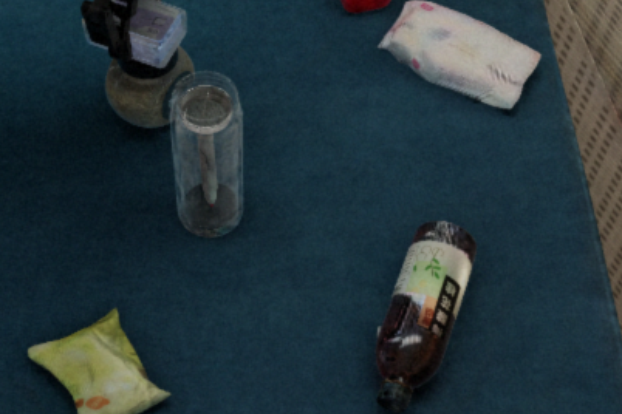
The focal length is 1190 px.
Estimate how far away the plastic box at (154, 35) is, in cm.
120.9
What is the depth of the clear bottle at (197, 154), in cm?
112.1
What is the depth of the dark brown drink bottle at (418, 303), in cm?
112.0
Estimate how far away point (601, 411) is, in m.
1.123
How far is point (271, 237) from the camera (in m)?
1.215
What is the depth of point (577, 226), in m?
1.240
